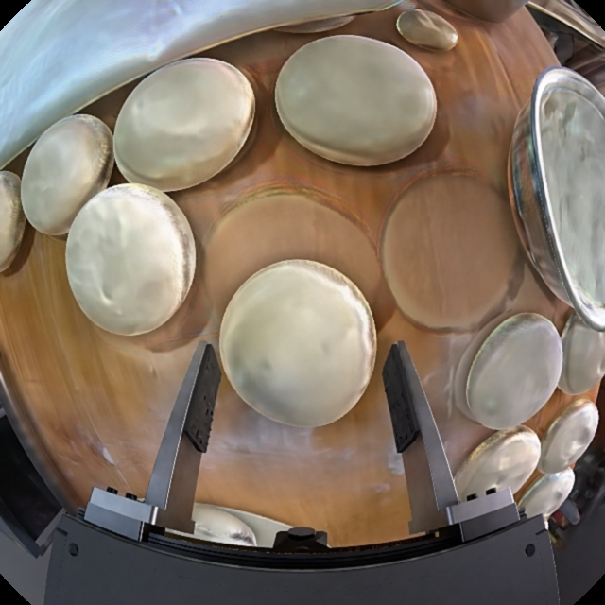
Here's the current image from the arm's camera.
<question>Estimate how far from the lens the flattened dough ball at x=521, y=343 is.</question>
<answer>Approx. 15.4 cm.</answer>
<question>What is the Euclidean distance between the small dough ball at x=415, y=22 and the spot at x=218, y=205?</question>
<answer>Approx. 20.7 cm.</answer>
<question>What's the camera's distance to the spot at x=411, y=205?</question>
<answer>Approx. 16.5 cm.</answer>
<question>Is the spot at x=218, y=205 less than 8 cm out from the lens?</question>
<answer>No.</answer>
